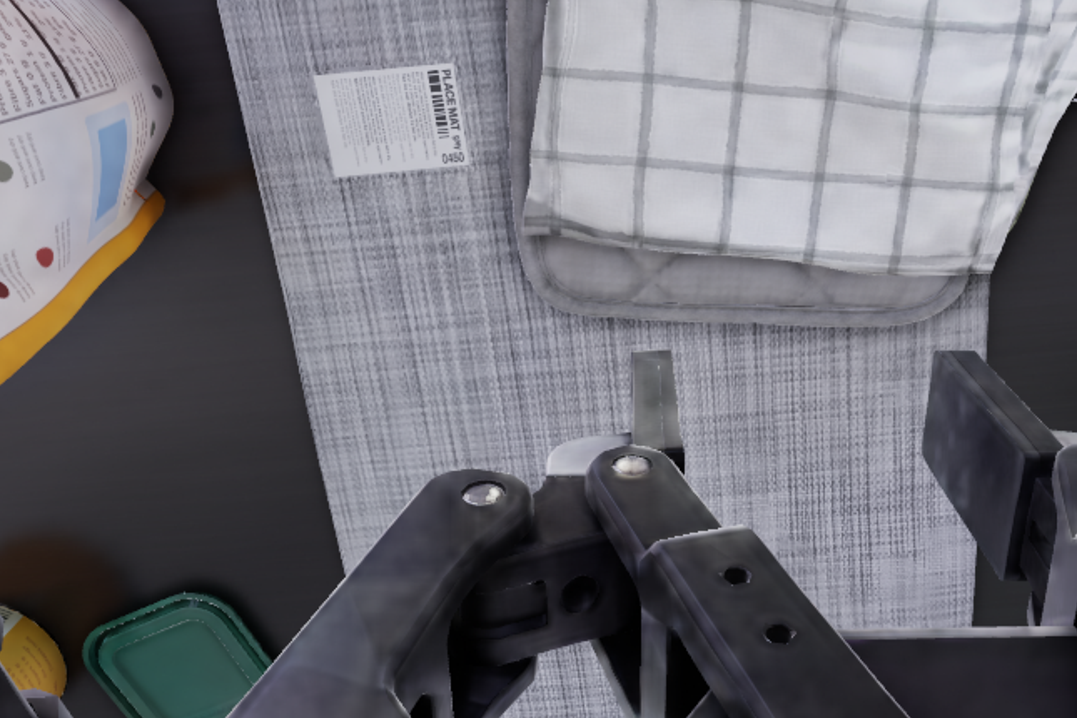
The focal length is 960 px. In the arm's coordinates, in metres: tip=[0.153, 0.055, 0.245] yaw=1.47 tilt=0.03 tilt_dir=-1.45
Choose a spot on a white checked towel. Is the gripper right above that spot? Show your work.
White checked towel: pixel (727, 9)
Where the gripper would land: (701, 132)
Error right in the image ≈ 0.009 m
Error up in the image ≈ 0.050 m
Image right, in the arm's axes = (cos(yaw), sin(yaw)) = (cos(1.47), sin(1.47)) = (0.101, 0.995)
Image up, in the arm's axes = (-sin(yaw), cos(yaw)) = (-0.995, 0.101)
Move = error right × image right + error up × image up = 0.009 × (0.101, 0.995) + 0.050 × (-0.995, 0.101) = (-0.049, 0.014) m
Goal = tip + move = (0.153, 0.055) + (-0.049, 0.014) = (0.104, 0.069) m
Length of the move = √((-0.049)² + 0.014²) = 0.051 m
Lined up (within 0.02 m)? 0.051 ≥ 0.02, so no
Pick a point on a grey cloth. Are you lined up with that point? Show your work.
Grey cloth: pixel (787, 293)
Where the gripper would land: (701, 132)
Error right in the image ≈ 0.043 m
Error up in the image ≈ -0.074 m
Image right, in the arm's axes = (cos(yaw), sin(yaw)) = (cos(1.47), sin(1.47)) = (0.101, 0.995)
Image up, in the arm's axes = (-sin(yaw), cos(yaw)) = (-0.995, 0.101)
Move = error right × image right + error up × image up = 0.043 × (0.101, 0.995) + (-0.074) × (-0.995, 0.101) = (0.078, 0.035) m
Goal = tip + move = (0.153, 0.055) + (0.078, 0.035) = (0.231, 0.090) m
Length of the move = √(0.078² + 0.035²) = 0.085 m
Lined up (within 0.02 m)? 0.085 ≥ 0.02, so no
